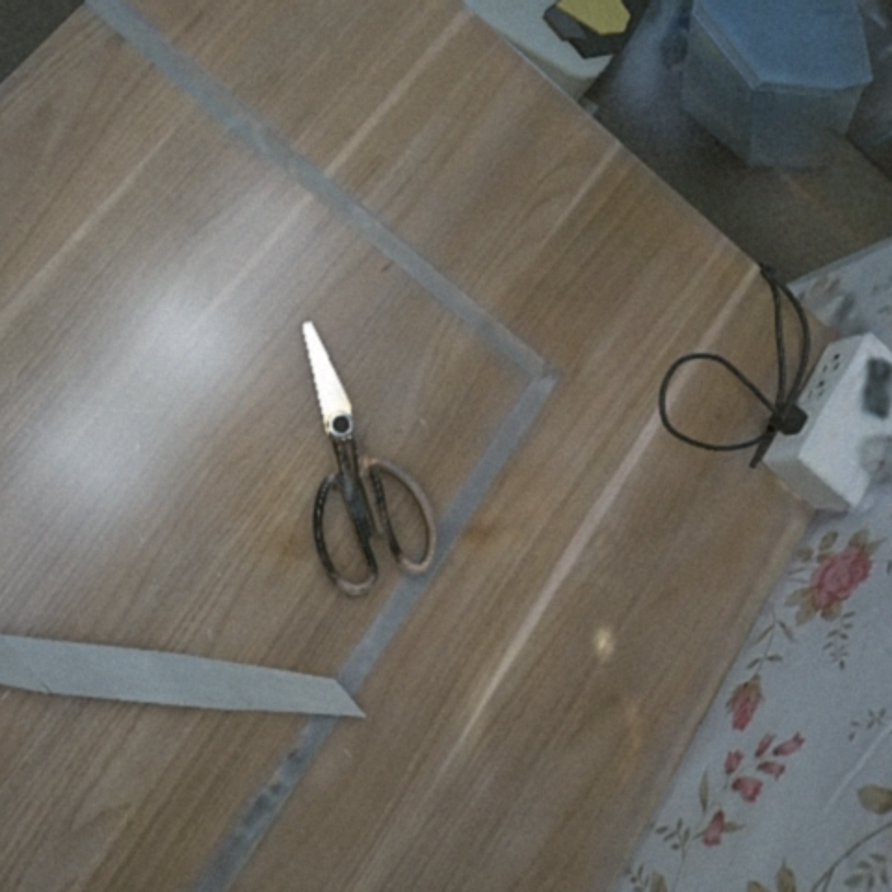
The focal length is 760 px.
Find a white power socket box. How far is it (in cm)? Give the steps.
Location: (852, 435)
Endpoints: (800, 496), (886, 347)
Size in pixels = √((886 − 800)² + (496 − 347)²) = 172 px
Physical size ≈ 14.8 cm
Depth = focal length × physical size / size in pixels = 760 × 14.8 / 172 = 65.4 cm
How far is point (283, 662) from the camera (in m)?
0.555
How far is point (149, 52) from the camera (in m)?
0.582
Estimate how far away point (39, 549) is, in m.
0.524
